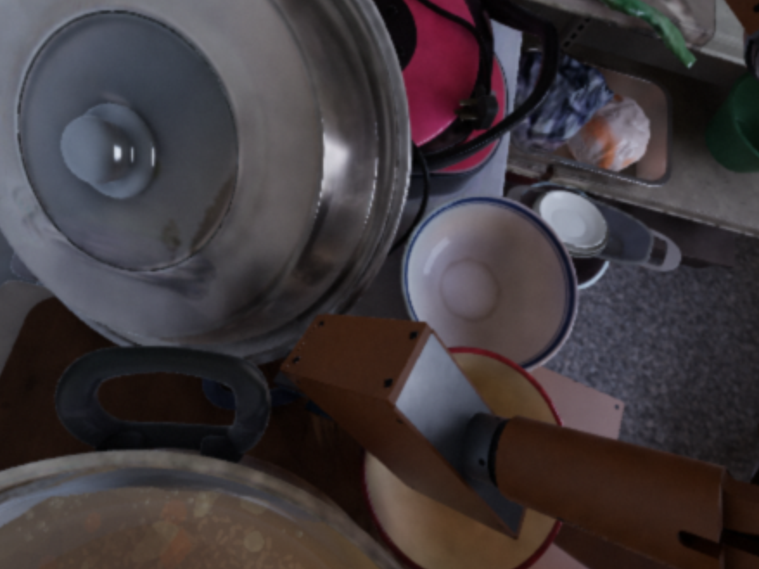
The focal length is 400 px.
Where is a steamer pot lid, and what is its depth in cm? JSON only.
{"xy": [218, 94], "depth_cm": 23.3}
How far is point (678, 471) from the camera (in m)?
0.146
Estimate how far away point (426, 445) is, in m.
0.188
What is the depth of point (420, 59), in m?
0.424
